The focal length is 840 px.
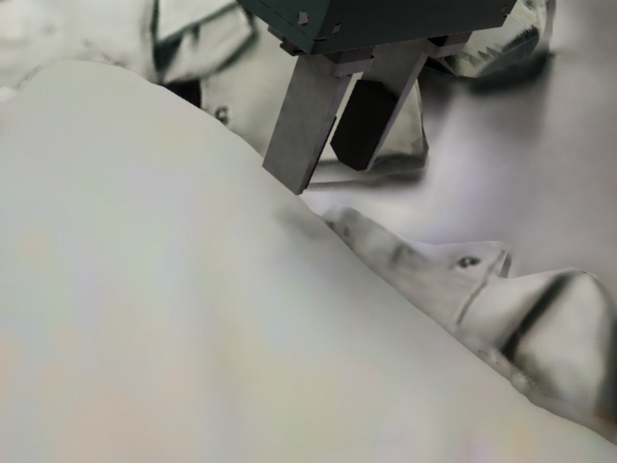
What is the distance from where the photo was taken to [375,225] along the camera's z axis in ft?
1.547

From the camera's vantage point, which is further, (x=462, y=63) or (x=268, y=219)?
(x=462, y=63)

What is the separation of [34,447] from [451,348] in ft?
0.620

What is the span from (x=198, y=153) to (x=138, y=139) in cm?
3.3

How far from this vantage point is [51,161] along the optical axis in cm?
42.3

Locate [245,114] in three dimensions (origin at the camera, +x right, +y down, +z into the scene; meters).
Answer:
(-0.037, -0.069, 0.494)

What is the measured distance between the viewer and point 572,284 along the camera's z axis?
0.413 m

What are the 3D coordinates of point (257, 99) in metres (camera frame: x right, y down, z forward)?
(-0.030, -0.078, 0.494)

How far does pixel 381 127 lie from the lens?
408 millimetres

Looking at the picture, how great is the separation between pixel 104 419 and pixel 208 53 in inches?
9.64

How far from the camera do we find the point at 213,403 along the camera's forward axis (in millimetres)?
327

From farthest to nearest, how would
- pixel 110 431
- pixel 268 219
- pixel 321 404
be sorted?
pixel 268 219 → pixel 321 404 → pixel 110 431

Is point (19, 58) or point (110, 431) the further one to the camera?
point (19, 58)

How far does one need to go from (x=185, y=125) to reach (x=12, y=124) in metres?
0.089

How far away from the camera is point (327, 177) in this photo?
49.9 cm

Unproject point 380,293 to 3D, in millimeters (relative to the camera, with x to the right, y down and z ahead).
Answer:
(35, 30, 405)

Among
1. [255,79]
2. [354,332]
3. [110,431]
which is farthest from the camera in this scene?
[255,79]

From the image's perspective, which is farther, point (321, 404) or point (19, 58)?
point (19, 58)

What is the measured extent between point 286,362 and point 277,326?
17 millimetres

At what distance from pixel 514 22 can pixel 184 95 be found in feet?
0.710

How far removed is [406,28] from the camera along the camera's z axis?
0.340m

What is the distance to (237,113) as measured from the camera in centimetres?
49.3

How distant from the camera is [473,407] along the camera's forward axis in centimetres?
36.2
